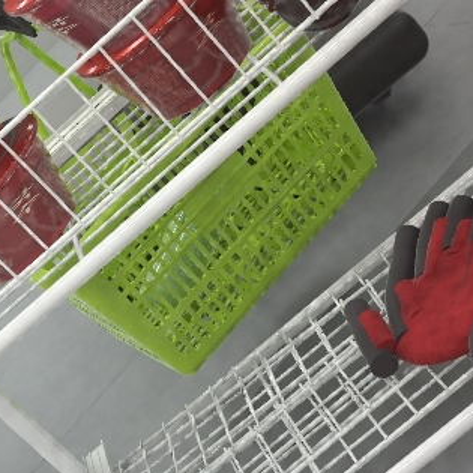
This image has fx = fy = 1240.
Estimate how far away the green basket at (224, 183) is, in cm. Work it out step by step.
True span ≈ 30.1 cm
Edges: (123, 342), (361, 133)
Span in the image = √((361 - 123)² + (342 - 133)²) = 317 px
Depth = focal length × true span / span in the image = 1240 × 30.1 / 317 = 117.7 cm
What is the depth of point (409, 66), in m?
1.413
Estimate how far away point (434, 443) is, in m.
0.847
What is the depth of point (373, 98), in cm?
142.5
